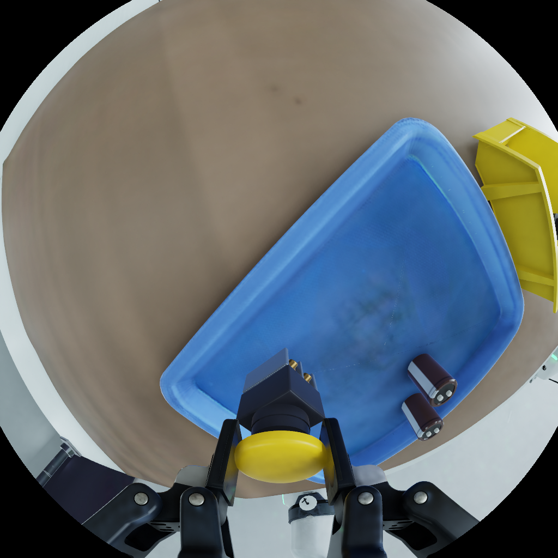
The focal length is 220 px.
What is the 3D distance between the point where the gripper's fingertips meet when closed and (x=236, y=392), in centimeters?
10.8

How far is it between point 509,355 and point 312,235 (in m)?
0.35

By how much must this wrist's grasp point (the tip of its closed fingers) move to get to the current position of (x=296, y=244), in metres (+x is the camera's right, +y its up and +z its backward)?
(0.010, 0.093, -0.044)

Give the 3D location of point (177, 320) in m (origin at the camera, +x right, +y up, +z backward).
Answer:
(-0.087, -0.036, -0.172)

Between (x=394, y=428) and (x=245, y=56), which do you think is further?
(x=394, y=428)

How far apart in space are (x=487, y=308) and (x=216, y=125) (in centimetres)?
31.5

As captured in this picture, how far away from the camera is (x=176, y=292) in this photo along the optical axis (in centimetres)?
16.7

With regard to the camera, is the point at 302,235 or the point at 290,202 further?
the point at 290,202

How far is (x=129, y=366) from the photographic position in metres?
0.19

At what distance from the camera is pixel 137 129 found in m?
0.14

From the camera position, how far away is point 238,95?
0.430 ft

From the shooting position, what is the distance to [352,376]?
0.567 feet

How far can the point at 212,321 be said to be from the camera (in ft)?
0.47

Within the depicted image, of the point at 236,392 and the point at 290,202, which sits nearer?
the point at 290,202

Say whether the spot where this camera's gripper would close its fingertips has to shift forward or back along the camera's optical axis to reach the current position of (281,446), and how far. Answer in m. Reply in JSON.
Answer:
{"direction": "back", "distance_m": 0.023}

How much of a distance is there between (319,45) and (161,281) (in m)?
0.26

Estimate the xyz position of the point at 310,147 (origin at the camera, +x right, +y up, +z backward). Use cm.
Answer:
(2.3, 9.7, -14.0)

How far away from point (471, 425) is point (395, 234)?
37.6cm

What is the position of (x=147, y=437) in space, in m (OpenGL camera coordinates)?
(-0.193, -0.233, -0.216)

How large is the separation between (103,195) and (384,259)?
0.26 meters

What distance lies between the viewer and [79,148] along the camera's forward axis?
139 mm

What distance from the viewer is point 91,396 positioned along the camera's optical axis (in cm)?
20.9

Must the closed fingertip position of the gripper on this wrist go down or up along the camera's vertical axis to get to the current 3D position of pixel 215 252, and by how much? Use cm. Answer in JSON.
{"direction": "up", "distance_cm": 9.3}

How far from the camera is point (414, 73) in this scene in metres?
0.11

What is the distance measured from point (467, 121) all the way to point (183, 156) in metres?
0.28
